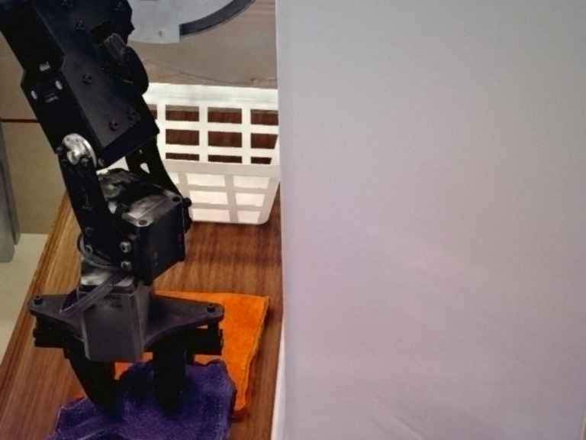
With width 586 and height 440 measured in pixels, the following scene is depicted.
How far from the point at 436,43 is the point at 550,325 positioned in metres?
0.164

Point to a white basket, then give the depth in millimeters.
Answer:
[201, 179], 963 millimeters

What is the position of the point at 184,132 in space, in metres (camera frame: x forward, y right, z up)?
(1.017, -0.083, 0.067)

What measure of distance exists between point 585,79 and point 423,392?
192 mm

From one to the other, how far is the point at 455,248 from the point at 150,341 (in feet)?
0.528

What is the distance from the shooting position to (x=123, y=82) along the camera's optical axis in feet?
1.993

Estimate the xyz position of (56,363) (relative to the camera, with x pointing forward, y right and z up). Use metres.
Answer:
(0.812, -0.144, -0.087)

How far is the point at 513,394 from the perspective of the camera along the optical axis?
66.6 cm

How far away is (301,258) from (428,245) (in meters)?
0.059

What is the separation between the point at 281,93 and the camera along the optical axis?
57.1cm

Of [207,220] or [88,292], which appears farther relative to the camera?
[207,220]

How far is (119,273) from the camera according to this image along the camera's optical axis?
633 mm

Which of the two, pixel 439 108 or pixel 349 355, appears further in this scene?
pixel 349 355

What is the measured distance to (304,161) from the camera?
0.589 metres

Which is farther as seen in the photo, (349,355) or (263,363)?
(263,363)

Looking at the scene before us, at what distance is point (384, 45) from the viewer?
55.2cm

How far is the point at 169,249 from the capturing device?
0.634 meters

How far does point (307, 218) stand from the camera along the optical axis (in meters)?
0.608
